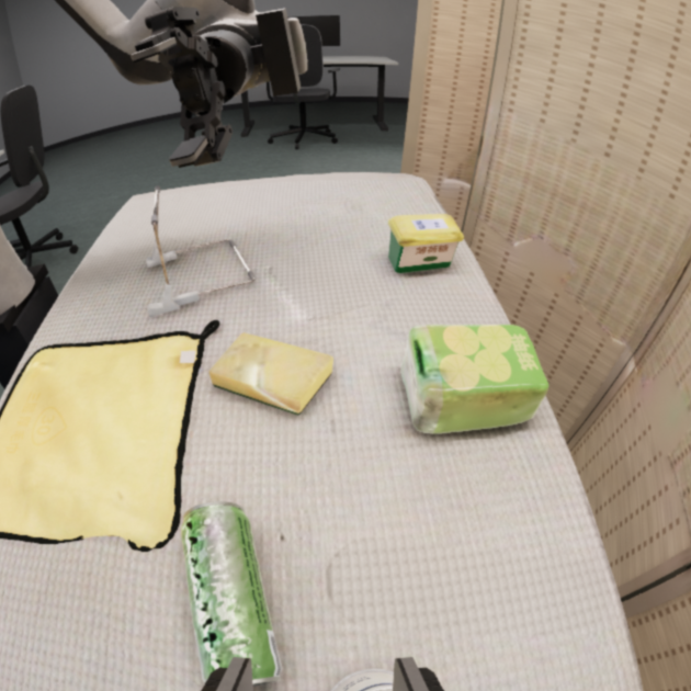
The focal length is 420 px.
Prompt: Now determine: the green can near (241,602) or the yellow towel near (88,411), which is farther from the camera?
Response: The yellow towel.

Prompt: Okay, the green tissue pack near (500,381) versus the wire rack near (183,298): which one's closer to the camera?
Response: The green tissue pack.

Prompt: What's the distance to the box near (428,255) from the camera position?
Response: 0.585 metres.

Prompt: Which of these two is further from the camera: the spot at pixel (460,384), the yellow sponge near (257,358)?
Response: The yellow sponge near (257,358).

Prompt: How far into the scene is the spot at pixel (670,414), counting from the camera?
Response: 0.552 metres.

Prompt: Which is further into the scene, the spot at pixel (412,463) or the spot at pixel (639,52)?
Response: The spot at pixel (639,52).

Prompt: Depth to the spot at pixel (464,478), please.
Response: 0.365 metres.

